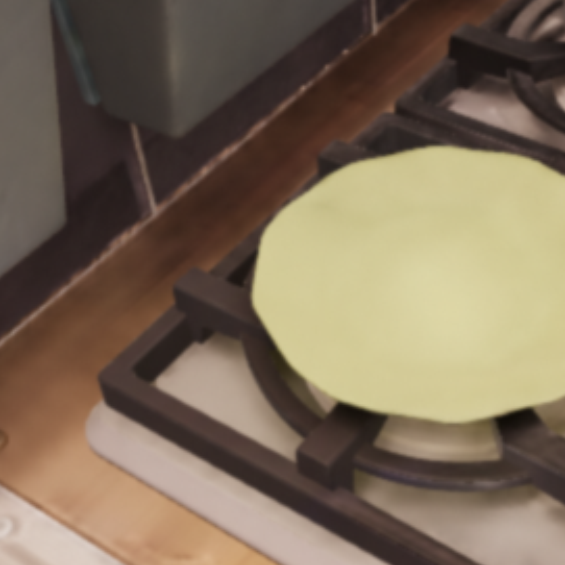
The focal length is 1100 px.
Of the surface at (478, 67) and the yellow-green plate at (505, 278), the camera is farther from the surface at (478, 67).
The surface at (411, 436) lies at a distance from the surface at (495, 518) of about 1 inch.
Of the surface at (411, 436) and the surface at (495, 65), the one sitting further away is the surface at (495, 65).
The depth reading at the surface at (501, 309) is 11 inches.
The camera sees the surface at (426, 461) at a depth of 10 inches.
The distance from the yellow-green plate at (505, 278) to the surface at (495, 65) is 4 inches.
